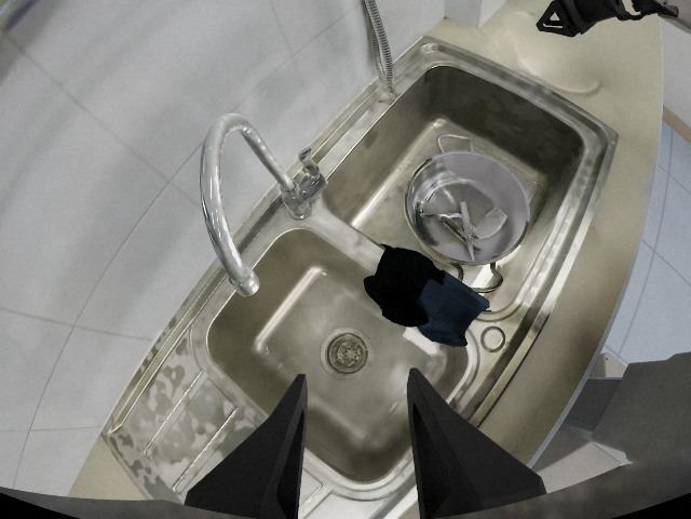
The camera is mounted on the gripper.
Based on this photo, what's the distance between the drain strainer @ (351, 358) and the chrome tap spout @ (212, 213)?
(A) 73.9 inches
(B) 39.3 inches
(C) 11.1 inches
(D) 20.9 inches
D

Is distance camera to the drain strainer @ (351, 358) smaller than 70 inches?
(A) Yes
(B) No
A

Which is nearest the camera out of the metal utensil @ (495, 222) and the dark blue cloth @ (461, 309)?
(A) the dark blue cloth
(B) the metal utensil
A

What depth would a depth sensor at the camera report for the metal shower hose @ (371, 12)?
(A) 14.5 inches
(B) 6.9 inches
A

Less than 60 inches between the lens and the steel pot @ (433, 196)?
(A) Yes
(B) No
A

